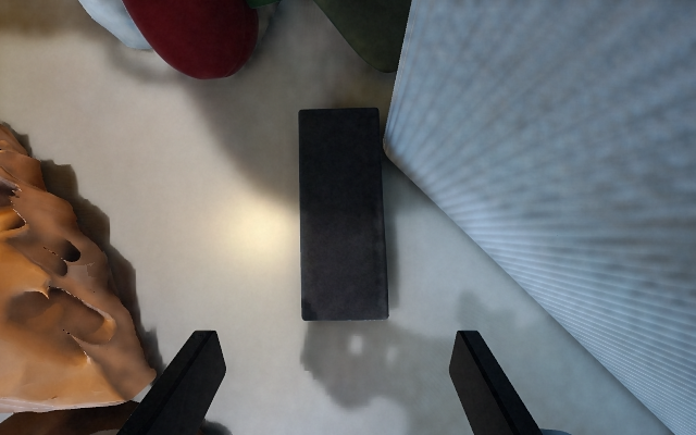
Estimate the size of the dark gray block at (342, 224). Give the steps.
True size ~ 12.3 cm
Opposite edges: (340, 107), (345, 320)
Size in pixels = sqrt((345 - 340)**2 + (320 - 107)**2) = 213 px
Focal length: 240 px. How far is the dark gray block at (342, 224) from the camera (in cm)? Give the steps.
Distance from the camera = focal length * true size / size in pixels = 240 * 12.3 / 213 = 13.9 cm
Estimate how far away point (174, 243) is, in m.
0.166
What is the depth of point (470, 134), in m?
0.083
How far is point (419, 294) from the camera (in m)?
0.162
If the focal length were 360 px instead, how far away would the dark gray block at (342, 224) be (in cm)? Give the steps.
Distance from the camera = focal length * true size / size in pixels = 360 * 12.3 / 213 = 20.8 cm
